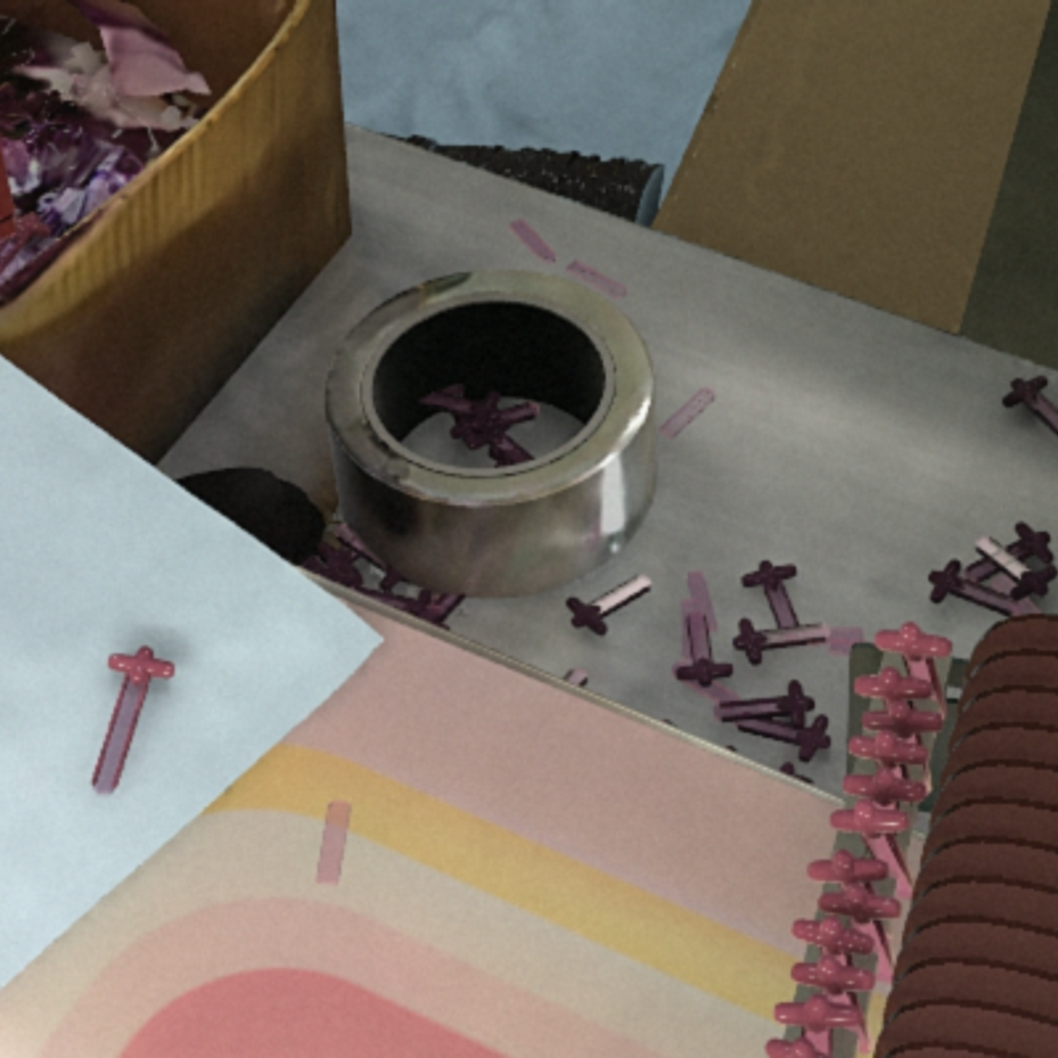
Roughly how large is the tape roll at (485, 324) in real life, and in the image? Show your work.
Actual size ~ 10.4 cm
Edges: (330, 441), (655, 428)
Apparent size = sqrt((655 - 330)**2 + (441 - 428)**2) = 325 px
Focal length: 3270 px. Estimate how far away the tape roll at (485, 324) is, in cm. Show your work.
Distance from the camera = focal length * actual size / apparent size = 3270 * 10.4 / 325 = 104.6 cm
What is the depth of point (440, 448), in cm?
110.7
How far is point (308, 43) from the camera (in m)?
1.08
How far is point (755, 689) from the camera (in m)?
1.02
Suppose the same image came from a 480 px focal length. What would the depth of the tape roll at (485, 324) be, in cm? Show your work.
Distance from the camera = focal length * actual size / apparent size = 480 * 10.4 / 325 = 15.4 cm
